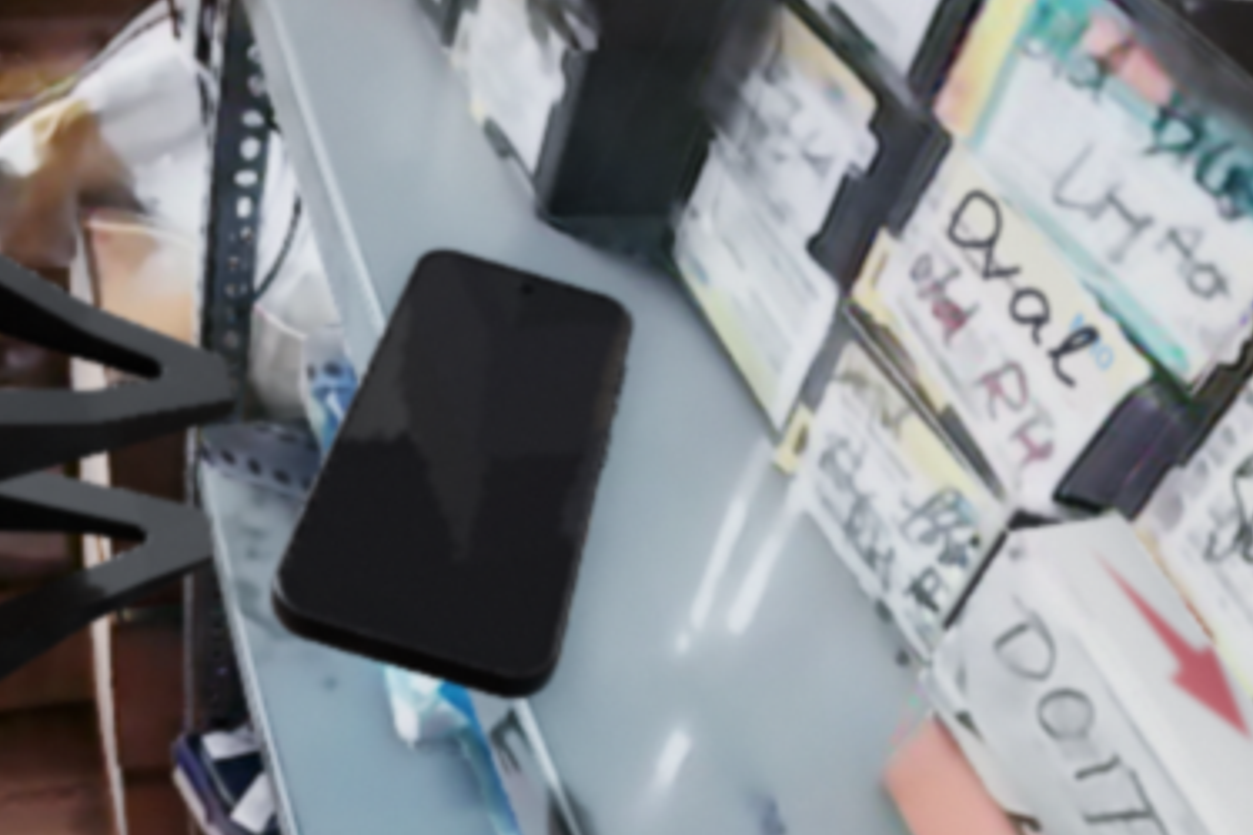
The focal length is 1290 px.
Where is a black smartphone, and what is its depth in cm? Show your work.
Position in the image: (452, 472)
Edges: (337, 432), (594, 509)
Size in pixels = √((594 - 337)² + (509 - 432)²) = 268 px
Real size ≈ 7.2 cm
Distance = focal length · real size / size in pixels = 1290 · 7.2 / 268 = 34.7 cm
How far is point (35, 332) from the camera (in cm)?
23.8
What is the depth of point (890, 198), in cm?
35.0
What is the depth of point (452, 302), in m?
0.392
